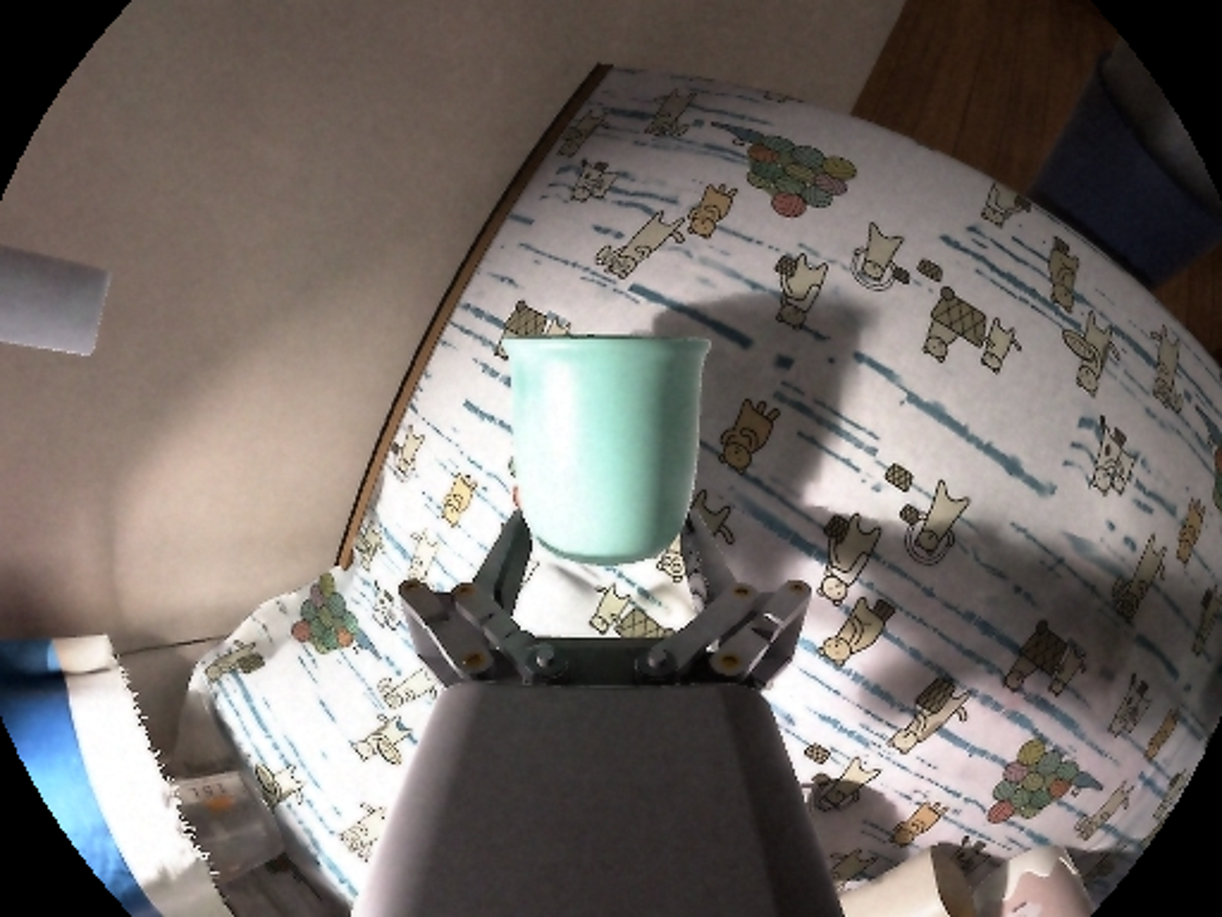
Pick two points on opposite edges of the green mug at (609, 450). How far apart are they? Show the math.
Actual size: about 7.2 cm
Opposite edges: (513, 450), (696, 450)
Size in the image = 696 - 513 = 183 px
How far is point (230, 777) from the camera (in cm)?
19.4
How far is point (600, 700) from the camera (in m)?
0.09
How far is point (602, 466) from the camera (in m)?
0.16
